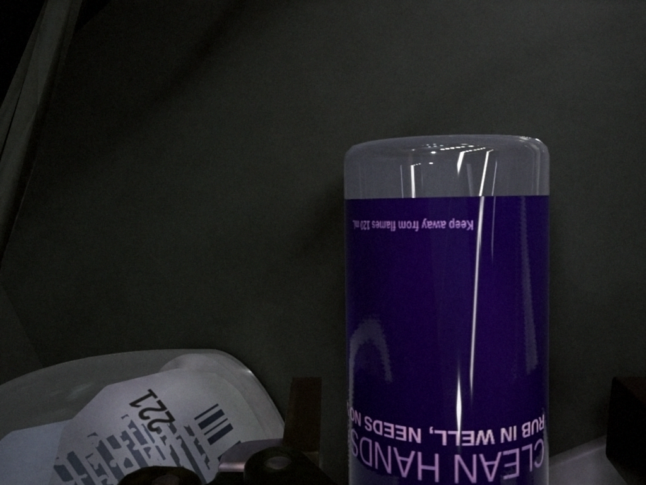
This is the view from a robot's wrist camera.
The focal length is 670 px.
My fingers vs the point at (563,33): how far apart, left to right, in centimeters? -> right by 2.6 centimetres
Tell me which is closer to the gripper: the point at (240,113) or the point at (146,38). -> the point at (240,113)
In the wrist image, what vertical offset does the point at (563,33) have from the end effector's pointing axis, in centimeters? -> up by 9.1 centimetres
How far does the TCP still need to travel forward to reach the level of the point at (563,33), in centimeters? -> approximately 1.9 centimetres
